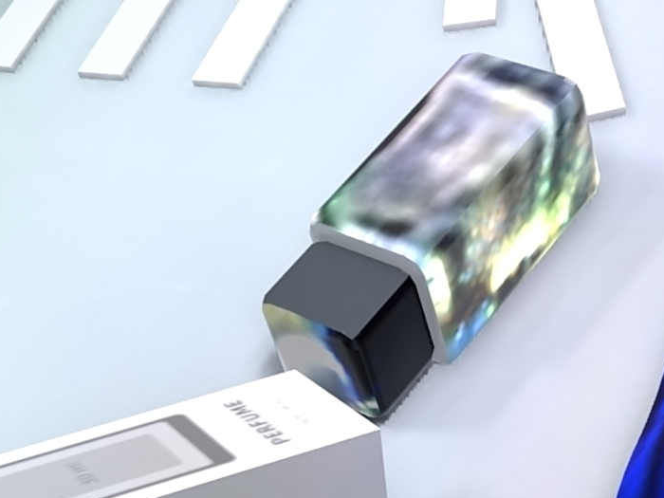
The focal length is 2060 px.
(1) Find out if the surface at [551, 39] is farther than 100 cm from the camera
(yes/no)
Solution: No.
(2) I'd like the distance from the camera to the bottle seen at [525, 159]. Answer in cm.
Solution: Roughly 50.8 cm.
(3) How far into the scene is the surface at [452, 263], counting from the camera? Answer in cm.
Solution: Roughly 49.5 cm.
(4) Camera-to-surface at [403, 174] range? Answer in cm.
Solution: Roughly 50.8 cm.
